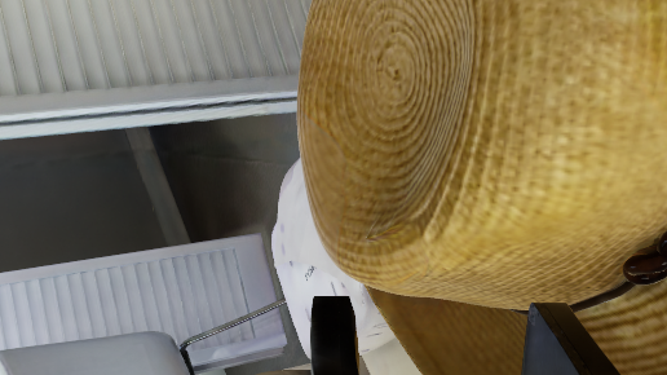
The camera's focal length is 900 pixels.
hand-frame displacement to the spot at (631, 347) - 9.6 cm right; 7.0 cm down; 14.5 cm forward
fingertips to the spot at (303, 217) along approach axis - 35.4 cm
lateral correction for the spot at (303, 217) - left
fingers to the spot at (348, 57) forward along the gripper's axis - 18.5 cm
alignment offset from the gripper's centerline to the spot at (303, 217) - 2.5 cm left; 8.8 cm down
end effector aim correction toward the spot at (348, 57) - 0.9 cm left; 3.1 cm up
